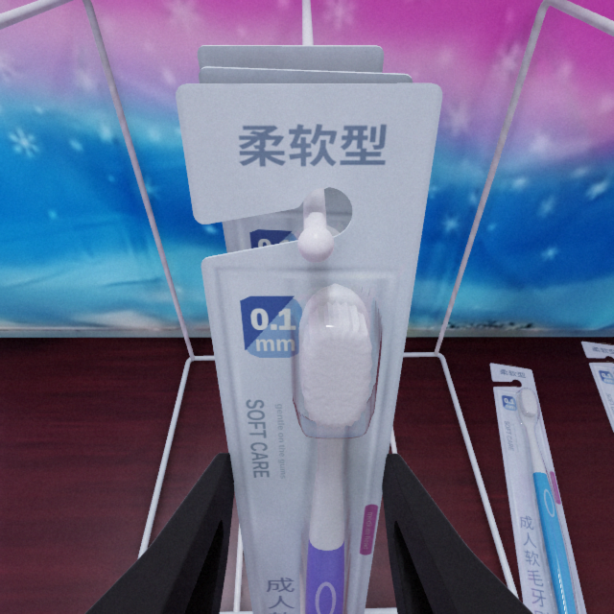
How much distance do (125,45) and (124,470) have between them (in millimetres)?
301

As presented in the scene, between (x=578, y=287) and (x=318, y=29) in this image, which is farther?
(x=578, y=287)

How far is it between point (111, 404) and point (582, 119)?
1.376 ft

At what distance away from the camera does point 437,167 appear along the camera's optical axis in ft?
0.950

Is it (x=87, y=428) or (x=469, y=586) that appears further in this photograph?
(x=87, y=428)

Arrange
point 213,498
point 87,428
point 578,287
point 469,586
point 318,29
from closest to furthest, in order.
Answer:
point 469,586, point 213,498, point 318,29, point 87,428, point 578,287

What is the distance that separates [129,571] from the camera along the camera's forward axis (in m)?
0.066

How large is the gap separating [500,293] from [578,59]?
0.630 feet

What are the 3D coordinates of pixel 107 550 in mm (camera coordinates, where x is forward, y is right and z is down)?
(293, -142, 174)

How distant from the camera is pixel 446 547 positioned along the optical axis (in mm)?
72

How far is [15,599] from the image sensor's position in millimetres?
273

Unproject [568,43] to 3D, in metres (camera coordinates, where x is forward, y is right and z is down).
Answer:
(0.221, 0.141, -0.142)

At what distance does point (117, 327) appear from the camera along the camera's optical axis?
1.416 feet

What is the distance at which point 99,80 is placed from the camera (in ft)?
0.783

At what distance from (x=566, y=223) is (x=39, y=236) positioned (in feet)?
1.357

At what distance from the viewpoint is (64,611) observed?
269mm

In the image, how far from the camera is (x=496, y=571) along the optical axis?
28.8 cm
